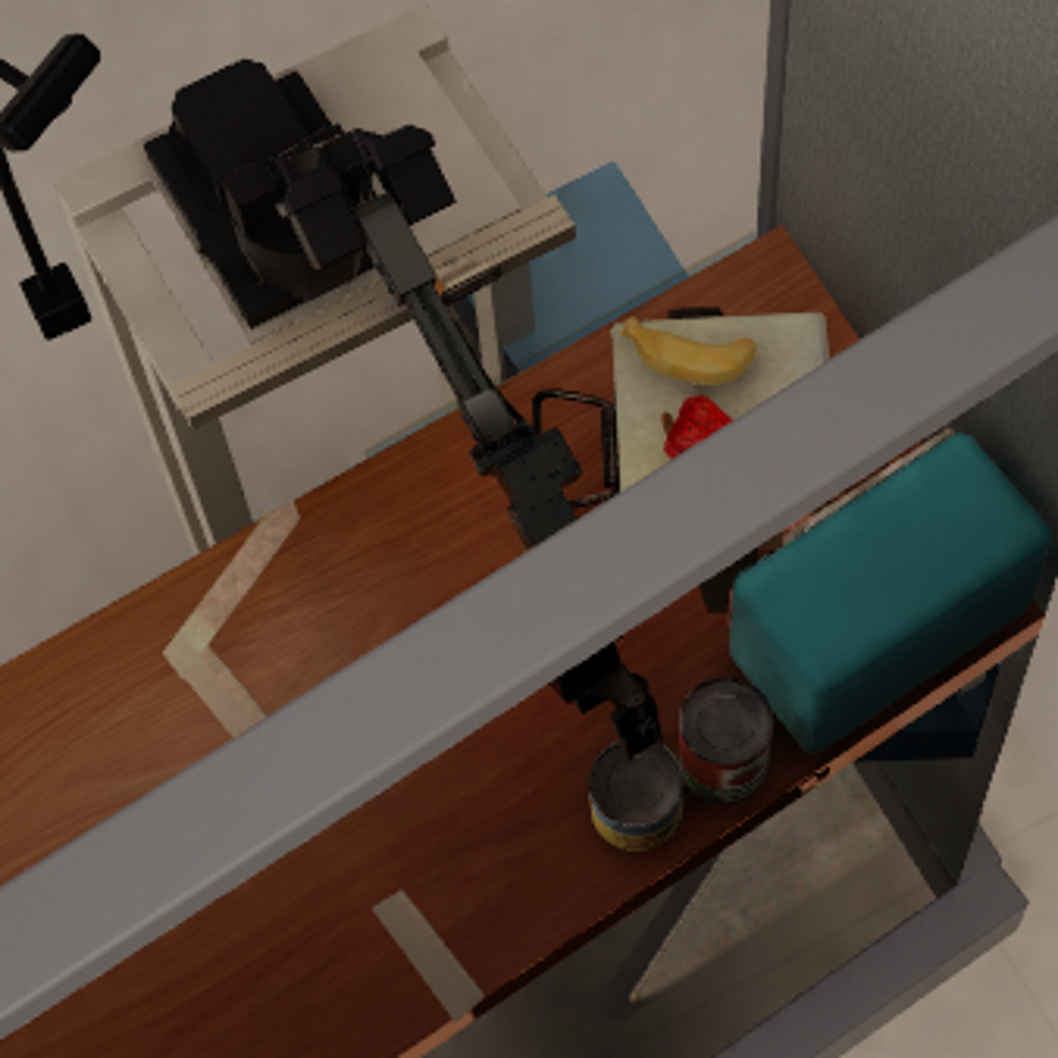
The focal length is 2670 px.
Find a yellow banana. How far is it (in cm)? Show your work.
Location: (649, 342)
Edges: (636, 345), (748, 366)
Apparent span = √((748 − 636)² + (366 − 345)²) = 114 px
Actual span ≈ 8.2 cm
Depth = focal length × actual span / apparent span = 2670 × 8.2 / 114 = 192.1 cm
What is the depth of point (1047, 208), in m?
1.626
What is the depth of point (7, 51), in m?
3.099
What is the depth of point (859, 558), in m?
1.840
